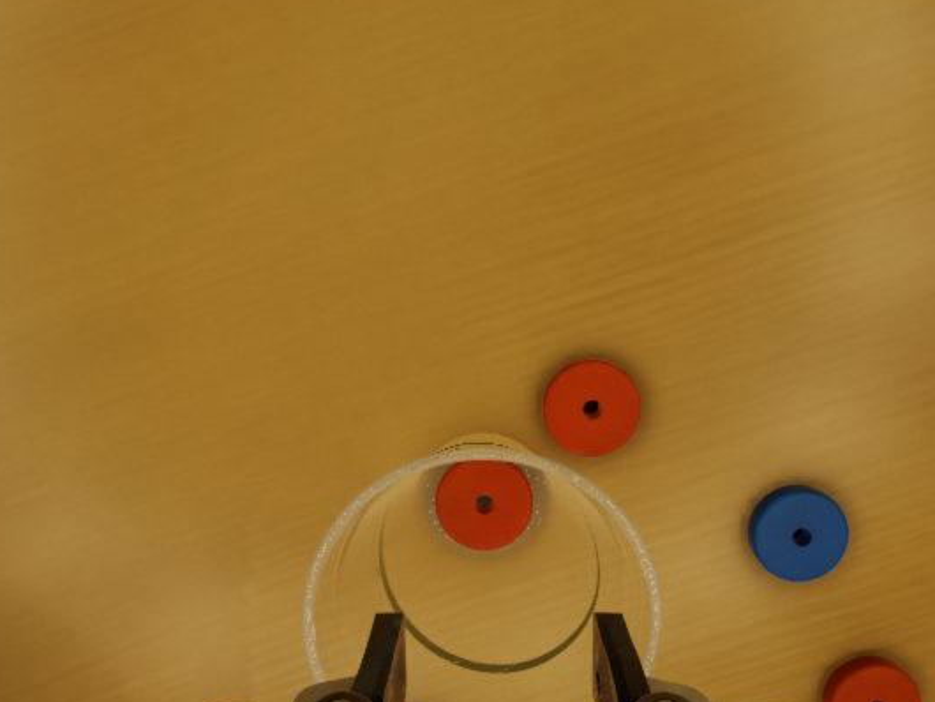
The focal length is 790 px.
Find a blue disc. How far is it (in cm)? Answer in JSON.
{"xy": [762, 533], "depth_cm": 31.1}
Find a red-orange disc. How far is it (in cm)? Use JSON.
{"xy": [579, 378], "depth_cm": 30.3}
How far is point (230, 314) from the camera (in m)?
0.308
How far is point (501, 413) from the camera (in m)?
0.314
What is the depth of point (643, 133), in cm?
30.1
